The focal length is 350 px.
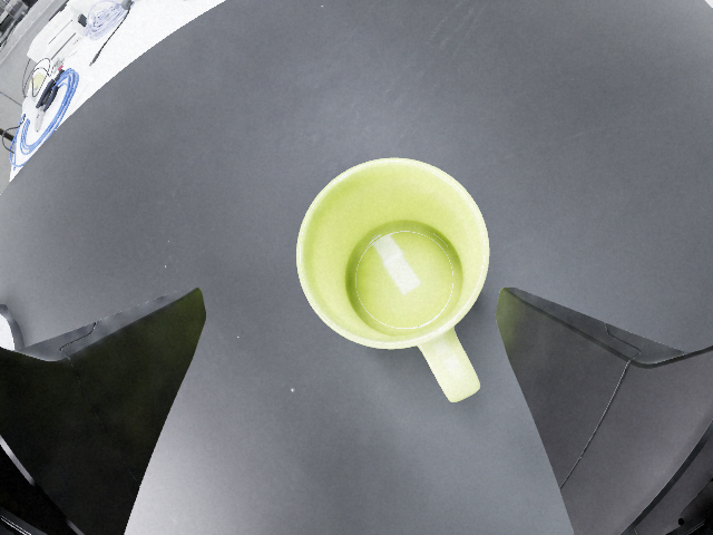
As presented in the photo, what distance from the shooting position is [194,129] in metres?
0.315

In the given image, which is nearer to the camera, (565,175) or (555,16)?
(565,175)

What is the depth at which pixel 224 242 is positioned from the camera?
28.0 cm

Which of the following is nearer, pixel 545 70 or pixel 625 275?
pixel 625 275

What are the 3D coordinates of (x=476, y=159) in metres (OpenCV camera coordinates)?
(0.090, -0.081, 0.249)

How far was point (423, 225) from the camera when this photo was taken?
0.767 ft

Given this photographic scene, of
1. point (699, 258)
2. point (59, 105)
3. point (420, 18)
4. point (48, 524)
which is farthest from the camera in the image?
point (59, 105)

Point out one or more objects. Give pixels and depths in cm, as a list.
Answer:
- blue cable coil (38, 142): 44.7 cm
- purple cable coil (105, 27): 48.0 cm
- yellow green mug (386, 224): 23.8 cm

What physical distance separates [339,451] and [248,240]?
0.176 m

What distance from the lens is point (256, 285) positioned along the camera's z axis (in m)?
0.266

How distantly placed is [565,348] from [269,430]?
234 millimetres

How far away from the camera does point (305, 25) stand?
31.5cm

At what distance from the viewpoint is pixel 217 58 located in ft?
1.093

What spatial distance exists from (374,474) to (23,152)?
0.834 metres

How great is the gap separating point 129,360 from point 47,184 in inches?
21.15

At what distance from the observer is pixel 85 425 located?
0.047 metres

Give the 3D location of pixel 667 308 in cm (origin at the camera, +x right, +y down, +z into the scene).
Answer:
(23.7, 3.1, 19.5)

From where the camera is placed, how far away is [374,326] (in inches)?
9.06
